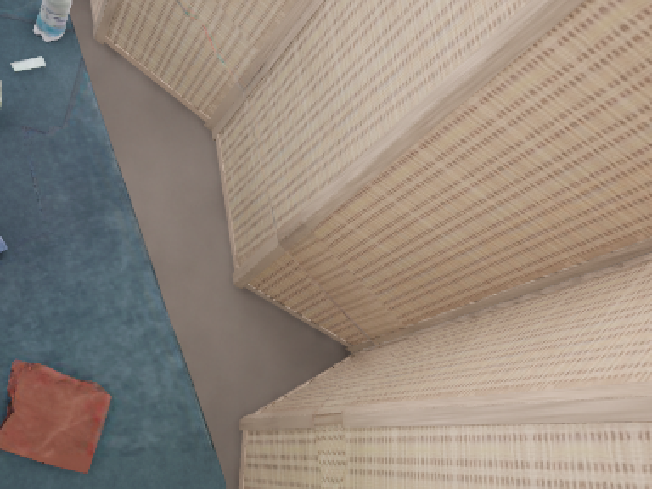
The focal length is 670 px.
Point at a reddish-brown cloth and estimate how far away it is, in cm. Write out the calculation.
Position in the image: (60, 421)
Opposite edges: (8, 404), (101, 430)
Apparent size = √((101 − 8)² + (430 − 404)²) = 97 px
Physical size ≈ 17.3 cm
Distance from the camera = focal length × physical size ÷ apparent size = 670 × 17.3 ÷ 97 = 119.5 cm
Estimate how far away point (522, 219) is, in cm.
139.9
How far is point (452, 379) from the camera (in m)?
1.352
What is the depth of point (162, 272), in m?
2.156
